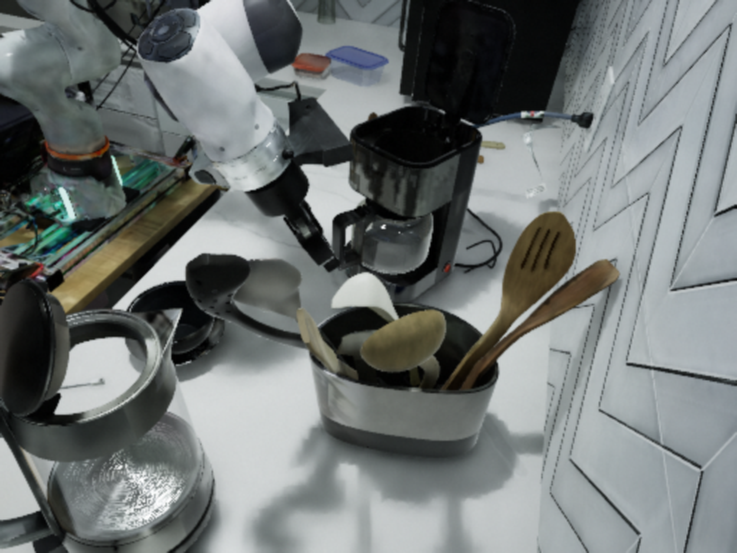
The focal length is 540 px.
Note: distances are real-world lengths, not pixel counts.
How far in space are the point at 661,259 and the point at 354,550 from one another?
41.3 cm

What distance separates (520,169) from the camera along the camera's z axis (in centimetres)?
122.0

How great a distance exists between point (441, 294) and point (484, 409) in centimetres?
30.1

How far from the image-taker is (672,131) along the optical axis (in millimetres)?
483

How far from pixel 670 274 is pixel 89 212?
3.783 feet

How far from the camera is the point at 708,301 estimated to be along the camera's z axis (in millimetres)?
329

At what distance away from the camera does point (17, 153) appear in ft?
3.889

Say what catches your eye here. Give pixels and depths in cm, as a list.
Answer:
- white rice paddle (353, 290): 57.7 cm
- clear plastic lunch box (350, 75): 149.6 cm
- brown wooden spatula (579, 290): 54.5 cm
- round wooden spoon (421, 344): 40.5 cm

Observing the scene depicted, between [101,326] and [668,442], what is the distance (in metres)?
0.450

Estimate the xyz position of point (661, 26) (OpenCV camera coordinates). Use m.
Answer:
(0.338, -0.288, 0.622)

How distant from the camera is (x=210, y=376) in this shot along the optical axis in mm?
721

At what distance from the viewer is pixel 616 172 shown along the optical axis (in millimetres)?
661

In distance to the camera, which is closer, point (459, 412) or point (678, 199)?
point (678, 199)

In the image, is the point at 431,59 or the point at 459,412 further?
the point at 431,59

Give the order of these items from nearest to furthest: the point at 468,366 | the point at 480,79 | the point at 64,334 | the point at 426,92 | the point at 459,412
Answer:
1. the point at 64,334
2. the point at 459,412
3. the point at 468,366
4. the point at 480,79
5. the point at 426,92

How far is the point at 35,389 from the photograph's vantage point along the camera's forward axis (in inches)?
14.37

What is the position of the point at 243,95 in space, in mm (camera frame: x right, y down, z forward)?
(-126, -182, 544)

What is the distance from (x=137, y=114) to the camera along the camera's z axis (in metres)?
1.741
